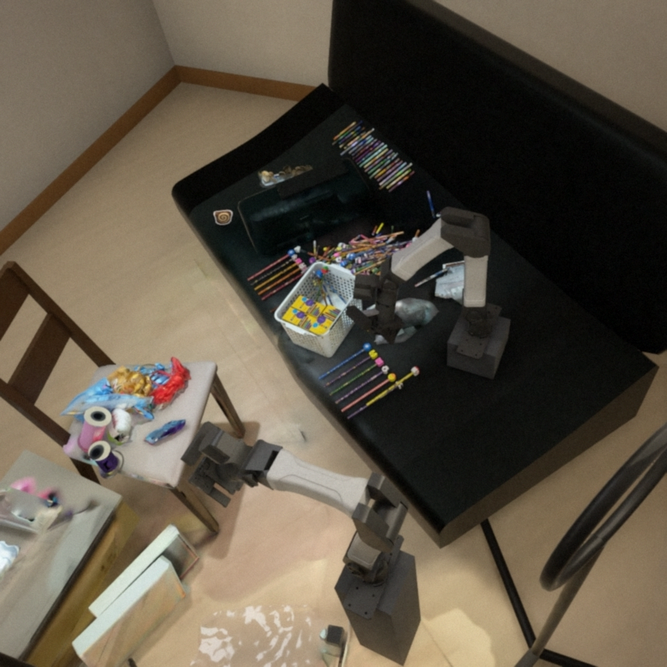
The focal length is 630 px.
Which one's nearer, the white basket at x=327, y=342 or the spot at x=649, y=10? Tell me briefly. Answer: the white basket at x=327, y=342
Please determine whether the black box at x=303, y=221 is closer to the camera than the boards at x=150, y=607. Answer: No.
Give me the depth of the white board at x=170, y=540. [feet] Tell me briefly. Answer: About 6.4 feet from the camera.
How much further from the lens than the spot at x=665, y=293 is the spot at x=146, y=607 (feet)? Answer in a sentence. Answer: That's about 1.0 feet.
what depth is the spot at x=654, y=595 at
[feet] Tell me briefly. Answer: 6.2 feet from the camera.
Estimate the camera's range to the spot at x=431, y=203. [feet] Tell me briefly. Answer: Depth: 7.3 feet.
